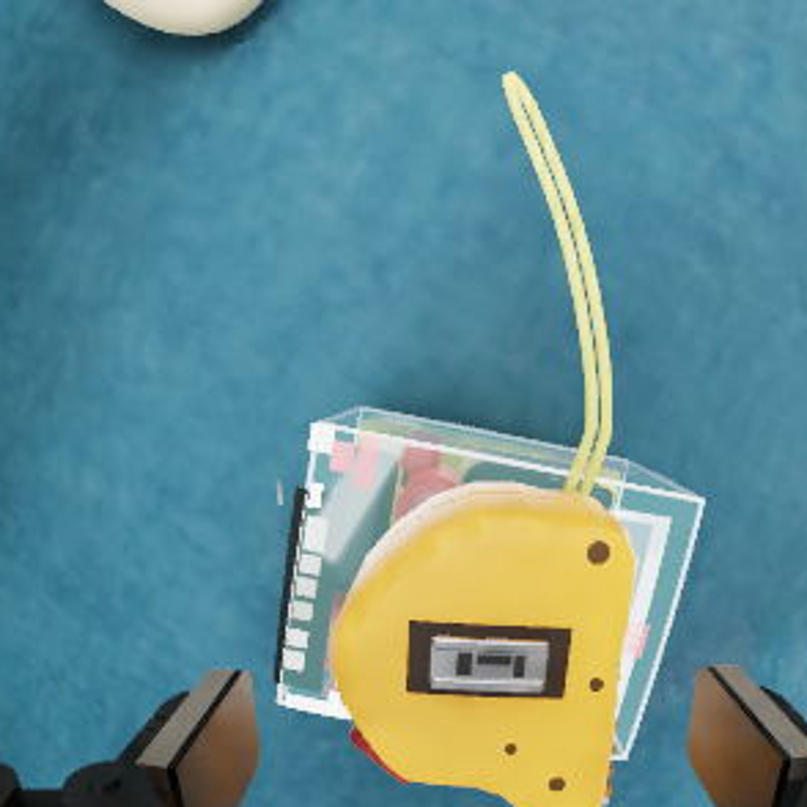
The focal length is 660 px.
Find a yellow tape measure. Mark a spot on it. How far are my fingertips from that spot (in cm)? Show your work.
Where the fingertips would meet: at (475, 706), depth ≈ 12.2 cm
Yellow tape measure: at (489, 577), depth ≈ 12.9 cm
Ahead = object depth - fingertip depth = 12.9 - 12.2 = 0.7 cm
Right of the fingertips ≈ 0.3 cm
Down from the fingertips ≈ -2.5 cm
Straight-line distance = √(ahead² + right² + down²) = √(0.7² + 0.3² + (-2.5)²) = 2.6 cm
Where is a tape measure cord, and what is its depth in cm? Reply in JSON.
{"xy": [591, 473], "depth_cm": 15.9}
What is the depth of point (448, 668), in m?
0.13
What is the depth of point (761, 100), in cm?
23.8
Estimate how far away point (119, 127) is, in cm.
24.0
